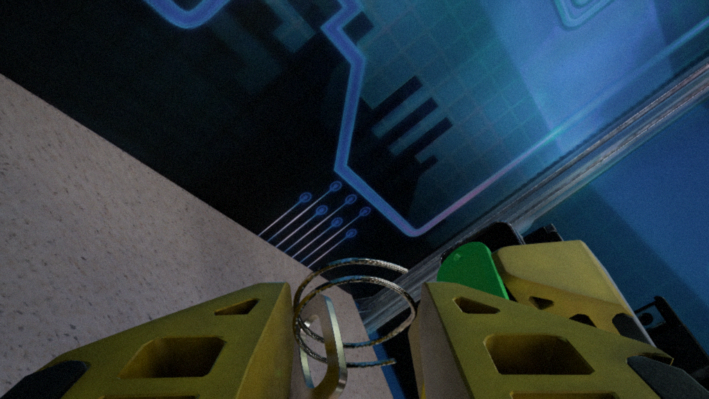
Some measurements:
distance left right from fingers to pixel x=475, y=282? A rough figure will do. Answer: 4 centimeters right
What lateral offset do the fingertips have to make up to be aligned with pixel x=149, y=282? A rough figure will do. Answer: 18 centimeters left
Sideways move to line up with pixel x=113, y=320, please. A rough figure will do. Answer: 18 centimeters left
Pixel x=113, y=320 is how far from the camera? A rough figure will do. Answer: ~42 centimeters
